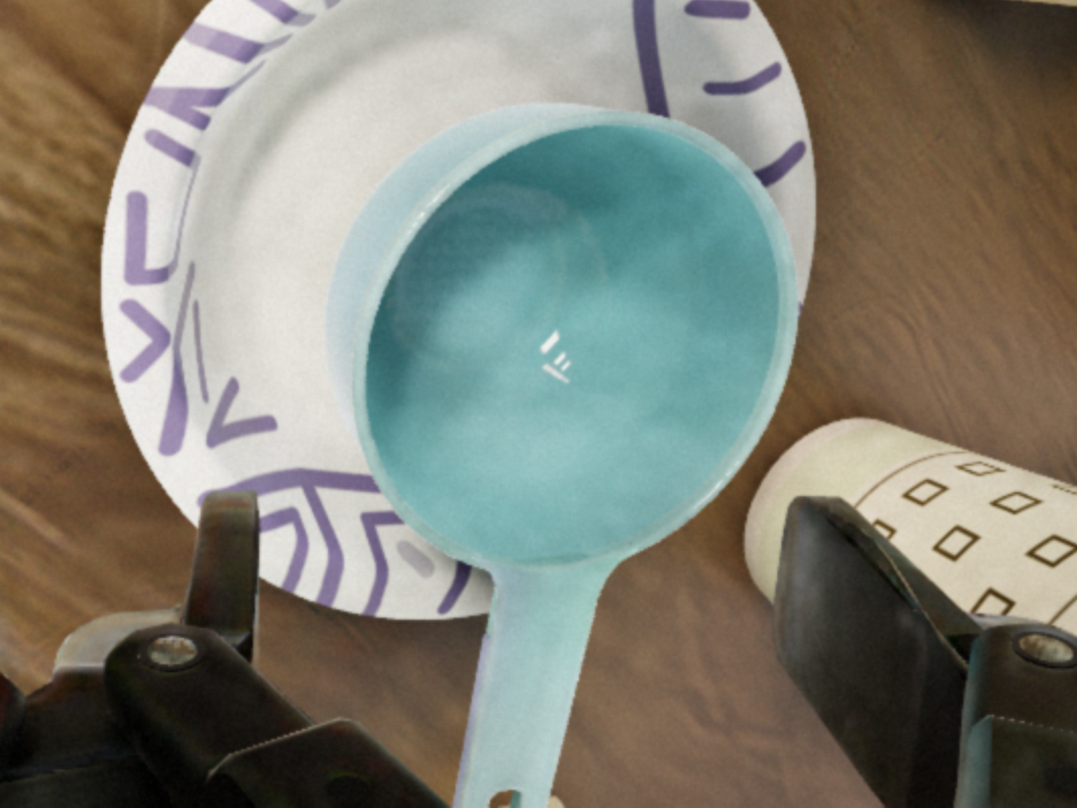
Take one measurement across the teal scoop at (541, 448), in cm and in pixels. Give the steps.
Actual span ≈ 8.4 cm
Endpoints: (323, 322), (678, 528)
Span in the image = sqrt((678 - 323)^2 + (528 - 322)^2) = 410 px
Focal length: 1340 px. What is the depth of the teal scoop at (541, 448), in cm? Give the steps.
Distance from the camera = focal length * actual span / span in the image = 1340 * 8.4 / 410 = 27.5 cm
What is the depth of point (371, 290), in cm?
23.0
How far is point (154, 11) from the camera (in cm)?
26.1
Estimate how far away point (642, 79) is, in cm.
27.9
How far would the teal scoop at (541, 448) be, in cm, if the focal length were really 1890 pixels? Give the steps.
Distance from the camera = focal length * actual span / span in the image = 1890 * 8.4 / 410 = 38.7 cm
